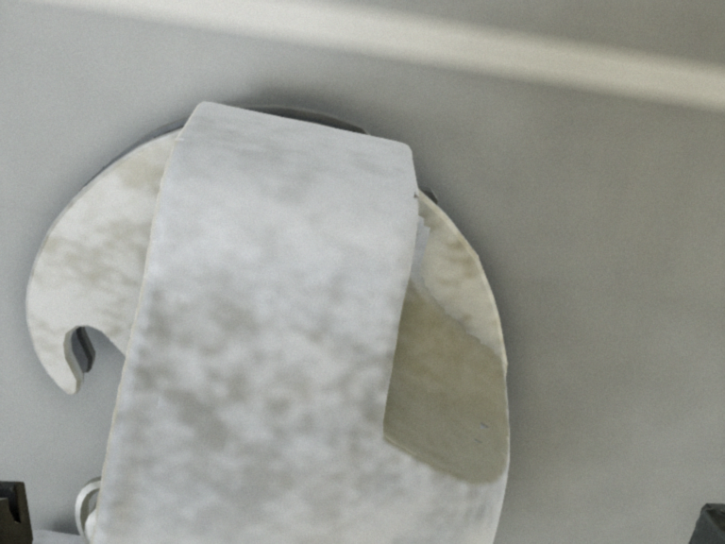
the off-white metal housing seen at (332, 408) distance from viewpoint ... 0.078 metres
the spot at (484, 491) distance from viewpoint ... 0.088 metres
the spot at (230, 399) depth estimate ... 0.076 metres
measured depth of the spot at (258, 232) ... 0.076 metres
